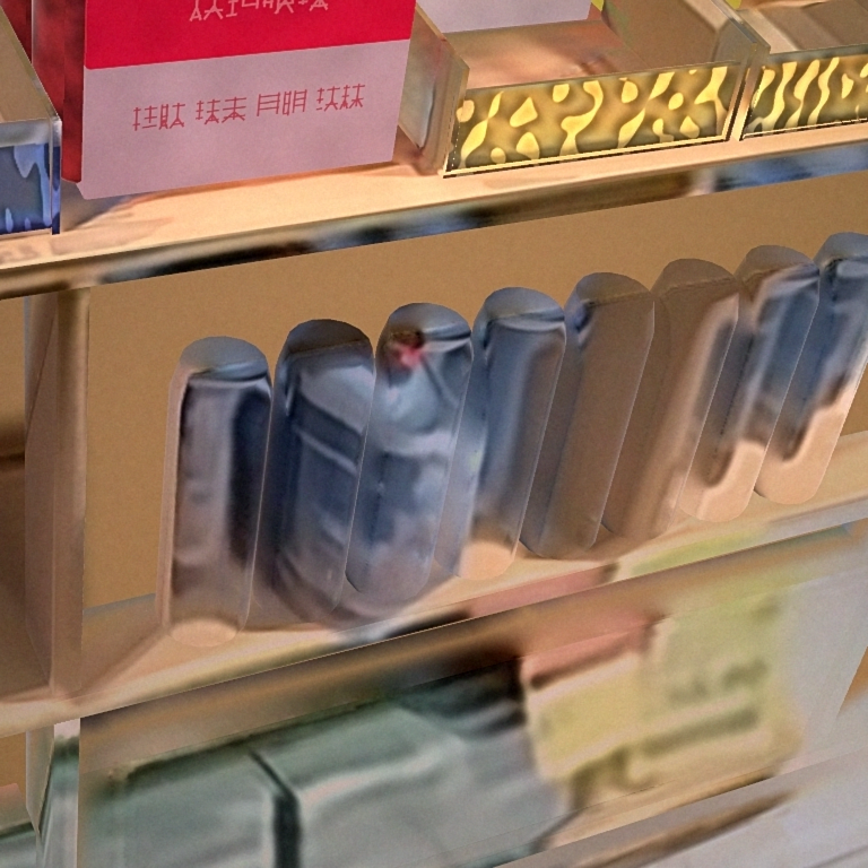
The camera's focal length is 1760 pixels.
**Question:** The cylindrical container seen at (192, 529) — how wide is it in reality, in cm? Number only.
**Answer:** 6.3

